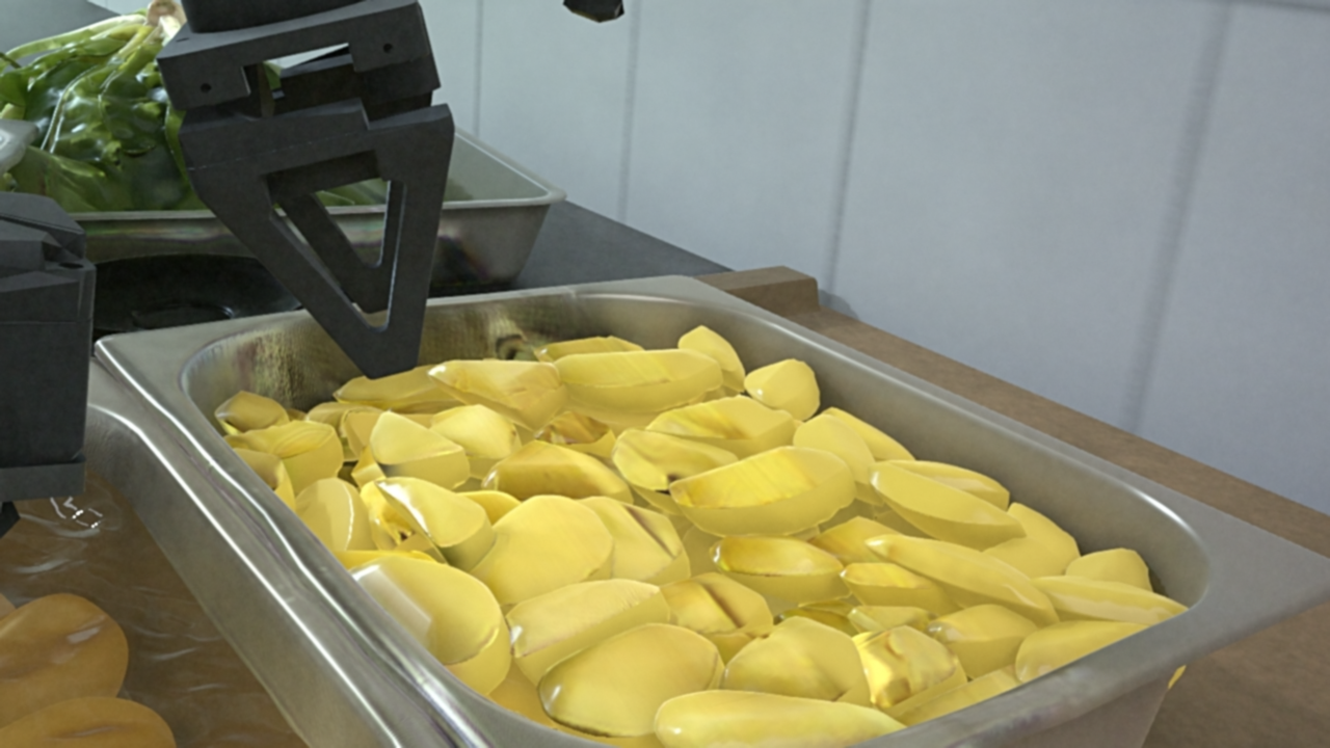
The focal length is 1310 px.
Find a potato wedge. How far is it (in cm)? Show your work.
Location: (415, 455)
Edges: (371, 435), (464, 482)
Size in the image = √((464 − 371)² + (482 − 435)²) = 104 px
Actual size ≈ 3.3 cm
Depth = focal length × actual size ÷ size in the image = 1310 × 3.3 ÷ 104 = 41.6 cm
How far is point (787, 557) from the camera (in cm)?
39.3
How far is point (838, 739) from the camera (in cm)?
29.2
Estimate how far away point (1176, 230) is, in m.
0.703
